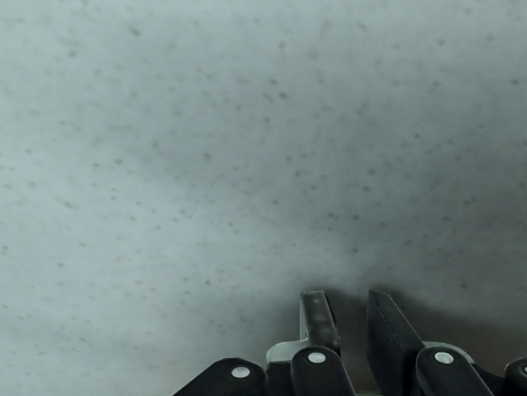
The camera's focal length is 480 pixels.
### For alignment with the spot at pixel <32, 364>, would you move the gripper left or right?
Left.

### distance left right from fingers to the spot at pixel <48, 274>?
Left 10.0cm.

### wrist camera: gripper needs up or down to point at the spot at pixel <48, 274>?
Up.

### Distance from the jaw tips to the spot at pixel <32, 364> along the approach axis?
2.2cm.

### How much up or down, in gripper terms, separates the jaws' aim from the spot at pixel <32, 364>?
Down 2.7cm.

### What's the approach distance from the fingertips to the spot at pixel <48, 274>?
0.7cm.

